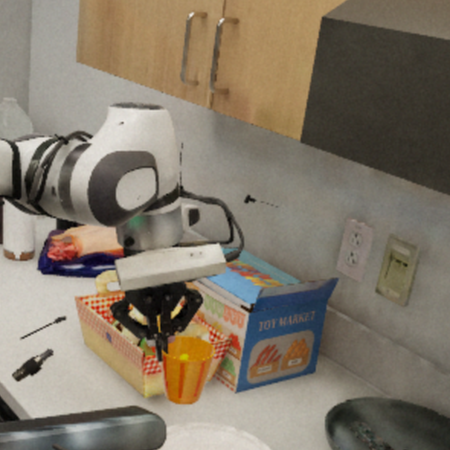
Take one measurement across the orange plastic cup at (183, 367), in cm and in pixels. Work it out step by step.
Real span ≈ 10.2 cm
Opposite edges: (174, 402), (192, 337)
Span in the image = √((192 − 174)² + (402 − 337)²) = 67 px
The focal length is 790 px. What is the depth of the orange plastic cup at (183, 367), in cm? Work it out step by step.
Distance = focal length × real span ÷ span in the image = 790 × 10.2 ÷ 67 = 120.3 cm
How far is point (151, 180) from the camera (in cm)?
93.2
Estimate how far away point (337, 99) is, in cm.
69.7
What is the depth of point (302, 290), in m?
1.422
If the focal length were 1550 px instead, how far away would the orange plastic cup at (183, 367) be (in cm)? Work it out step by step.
Distance = focal length × real span ÷ span in the image = 1550 × 10.2 ÷ 67 = 236.0 cm
